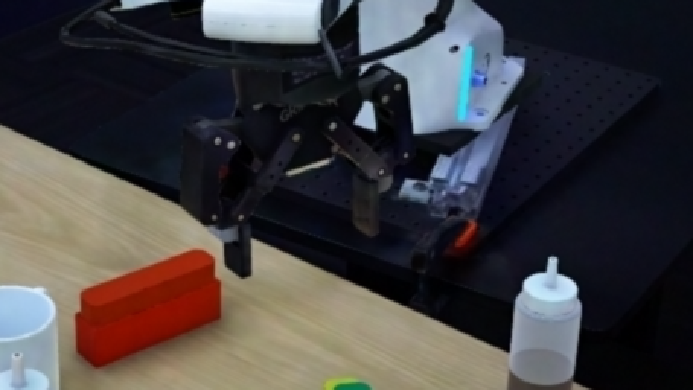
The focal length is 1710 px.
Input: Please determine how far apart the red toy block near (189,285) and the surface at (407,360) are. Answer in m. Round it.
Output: 0.2 meters.
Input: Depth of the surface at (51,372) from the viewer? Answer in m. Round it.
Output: 1.3 meters.
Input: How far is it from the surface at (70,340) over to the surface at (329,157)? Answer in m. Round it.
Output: 0.5 meters.
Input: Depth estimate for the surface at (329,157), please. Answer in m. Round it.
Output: 1.0 meters.
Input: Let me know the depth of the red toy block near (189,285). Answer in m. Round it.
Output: 1.4 meters.
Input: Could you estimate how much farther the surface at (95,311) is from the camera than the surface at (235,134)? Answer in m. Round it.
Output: 0.4 meters.
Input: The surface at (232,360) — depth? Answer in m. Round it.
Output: 1.4 meters.
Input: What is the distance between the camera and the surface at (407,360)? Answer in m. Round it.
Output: 1.4 meters.
